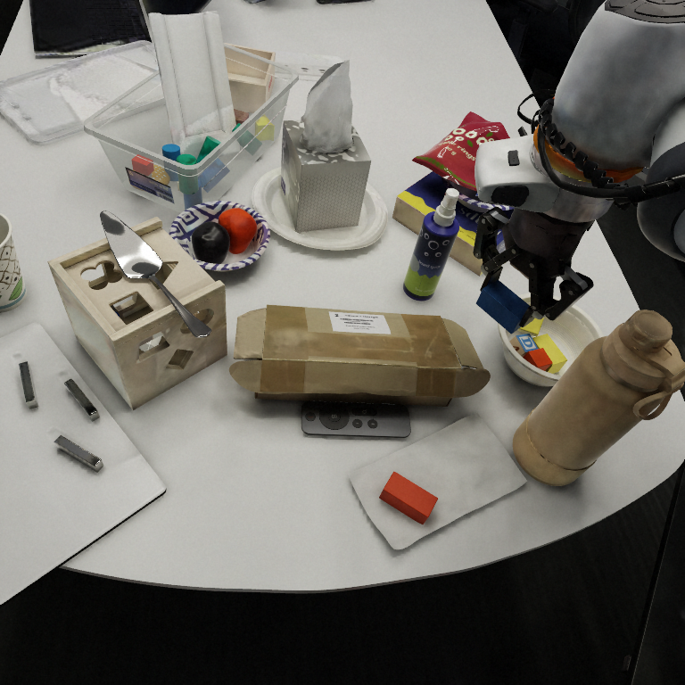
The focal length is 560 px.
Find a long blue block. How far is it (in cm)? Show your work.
Position in the image: (500, 310)
Endpoints: (482, 288), (520, 320)
Size in the image = sqrt((520 - 482)^2 + (320 - 288)^2) = 50 px
True size: about 5.9 cm
Depth = focal length * true size / size in the image = 560 * 5.9 / 50 = 66.1 cm
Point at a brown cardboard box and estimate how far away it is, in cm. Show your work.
Position in the image: (284, 351)
Endpoints: (233, 349), (482, 365)
Size in the image = sqrt((482 - 233)^2 + (365 - 349)^2) = 250 px
True size: about 31.3 cm
Depth = focal length * true size / size in the image = 560 * 31.3 / 250 = 70.1 cm
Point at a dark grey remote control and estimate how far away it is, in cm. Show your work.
Position in the image: (317, 422)
Endpoints: (301, 417), (410, 422)
Size in the image = sqrt((410 - 301)^2 + (422 - 417)^2) = 109 px
True size: about 14.1 cm
Depth = focal length * true size / size in the image = 560 * 14.1 / 109 = 72.4 cm
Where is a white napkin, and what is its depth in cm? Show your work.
Position in the image: (442, 478)
Endpoints: (417, 441), (458, 518)
Size in the image = sqrt((458 - 417)^2 + (518 - 441)^2) = 87 px
True size: about 10.5 cm
Depth = focal length * true size / size in the image = 560 * 10.5 / 87 = 67.6 cm
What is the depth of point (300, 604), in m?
1.31
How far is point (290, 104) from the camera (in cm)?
115.3
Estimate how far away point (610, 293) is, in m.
0.94
